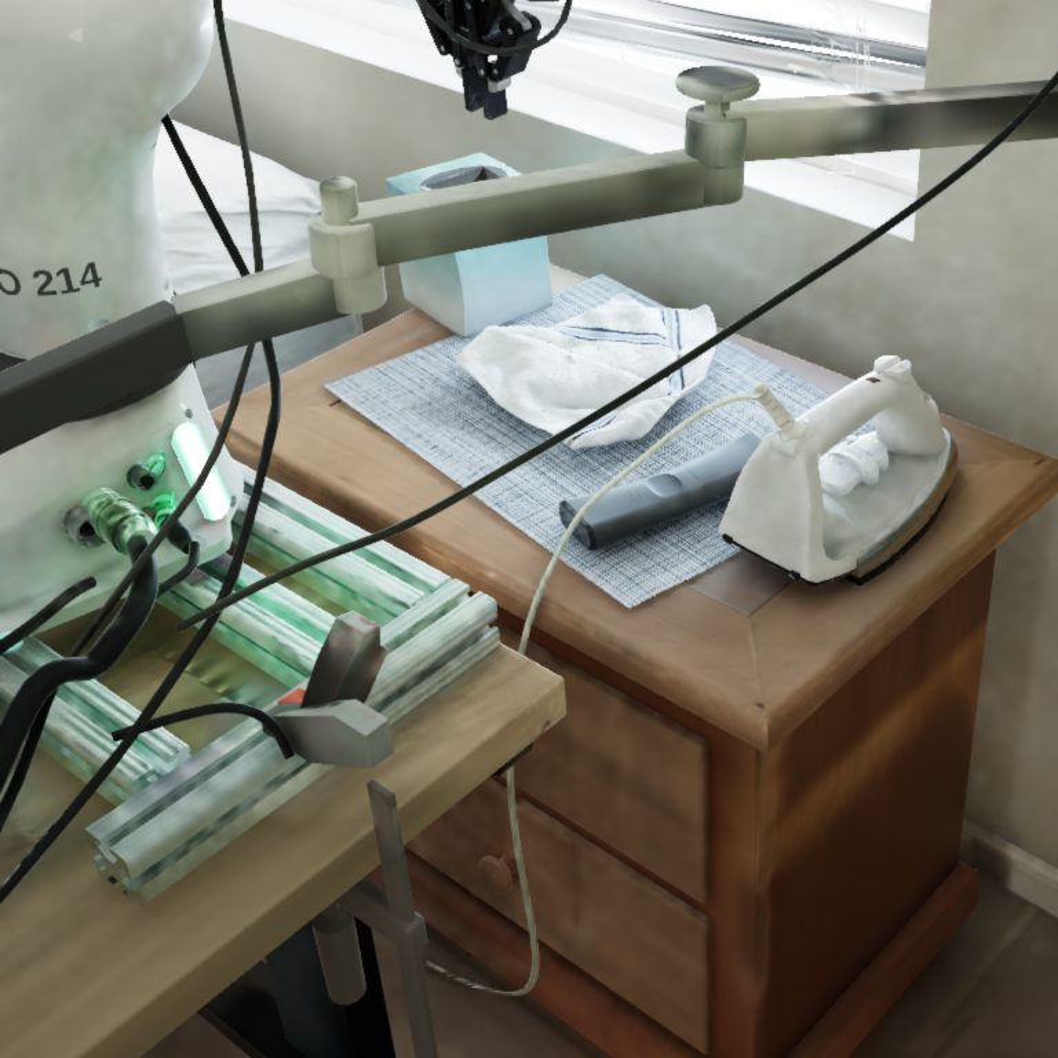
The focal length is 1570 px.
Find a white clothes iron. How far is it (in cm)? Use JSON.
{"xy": [868, 500], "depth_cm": 121.5}
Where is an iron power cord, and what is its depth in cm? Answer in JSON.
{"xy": [732, 398], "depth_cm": 112.4}
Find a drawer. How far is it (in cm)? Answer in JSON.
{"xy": [663, 956], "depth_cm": 138.8}
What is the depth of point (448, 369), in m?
1.474
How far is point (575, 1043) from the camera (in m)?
1.593
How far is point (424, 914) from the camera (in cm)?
165.9
